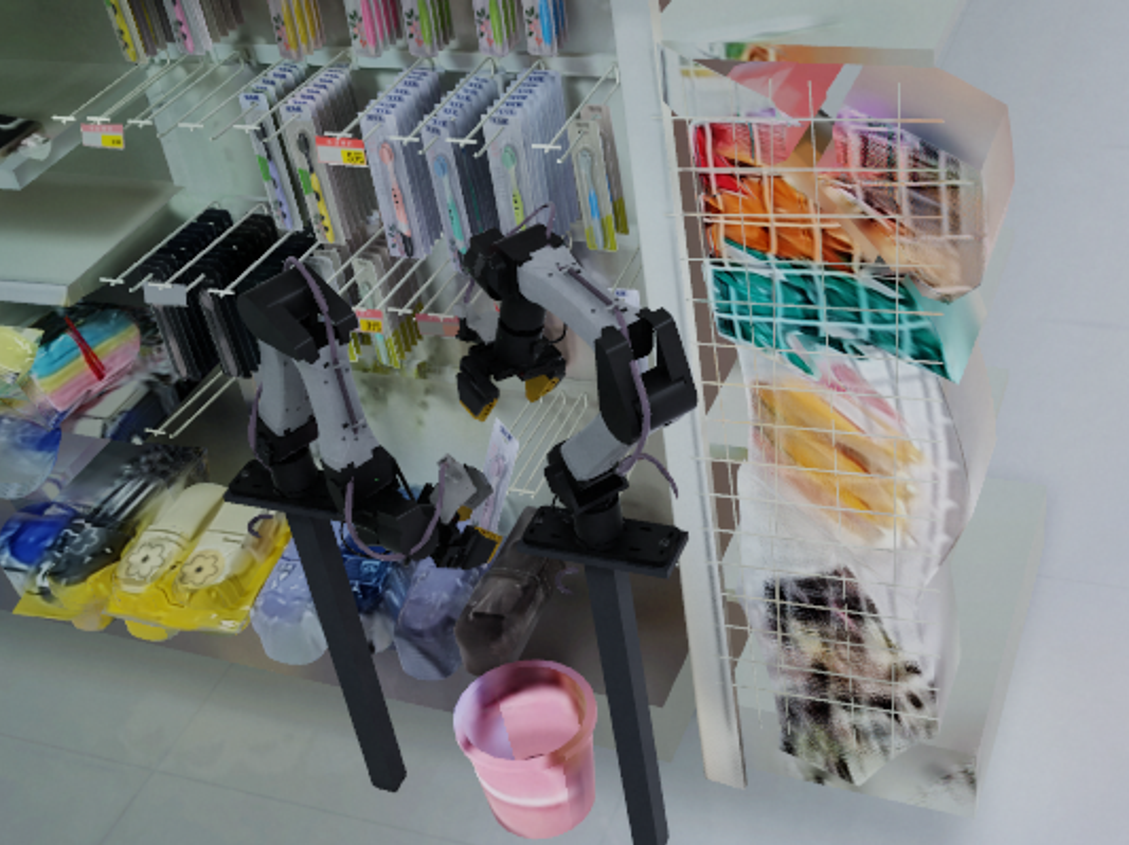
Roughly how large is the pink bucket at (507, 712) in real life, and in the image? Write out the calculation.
Real span: about 27.4 cm
Edges: (525, 660), (525, 838)
Apparent span = 838 - 660 = 178 px
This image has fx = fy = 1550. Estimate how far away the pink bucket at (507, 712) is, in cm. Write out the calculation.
Distance = focal length * real span / apparent span = 1550 * 27.4 / 178 = 238.6 cm
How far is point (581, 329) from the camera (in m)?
1.72
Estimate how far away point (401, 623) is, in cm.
251.3
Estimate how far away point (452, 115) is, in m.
2.07
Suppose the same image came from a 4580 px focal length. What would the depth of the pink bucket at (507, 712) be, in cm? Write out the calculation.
Distance = focal length * real span / apparent span = 4580 * 27.4 / 178 = 705.0 cm
